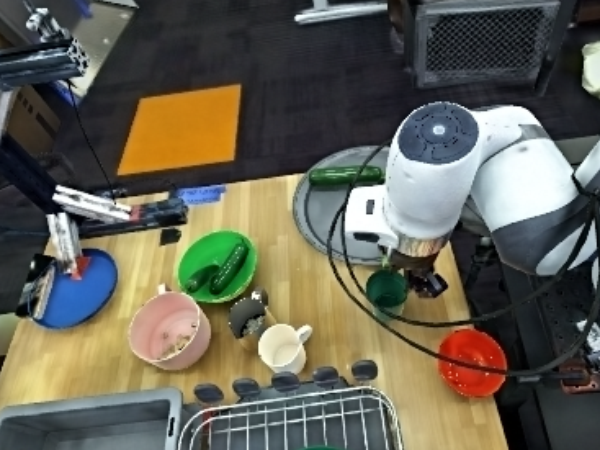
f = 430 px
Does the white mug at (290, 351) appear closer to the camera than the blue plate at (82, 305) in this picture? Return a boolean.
true
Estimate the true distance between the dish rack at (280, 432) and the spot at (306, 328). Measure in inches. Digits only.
6.6
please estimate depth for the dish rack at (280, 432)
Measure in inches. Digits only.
28.3
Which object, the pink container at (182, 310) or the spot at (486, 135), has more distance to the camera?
pink container at (182, 310)
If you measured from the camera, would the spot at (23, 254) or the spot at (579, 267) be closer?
spot at (579, 267)
